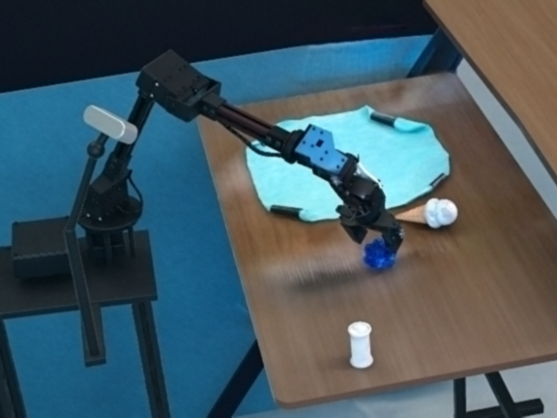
The distance from point 367,122 to the white spool at 359,332 is 63 centimetres.
When the white spool at 359,332 and point 367,122 are compared by distance to the camera, the closer is the white spool at 359,332.
In camera coordinates, point 320,298 has a depth of 187 centimetres.
Measured from the camera, point 137,116 is 192 centimetres away.
Point 320,298 and point 485,332 sit about 24 centimetres from each other.
As far as I can tell, point 453,313 is 182 centimetres from the camera.
Seen from the camera, point 259,226 lies at a depth of 204 centimetres.
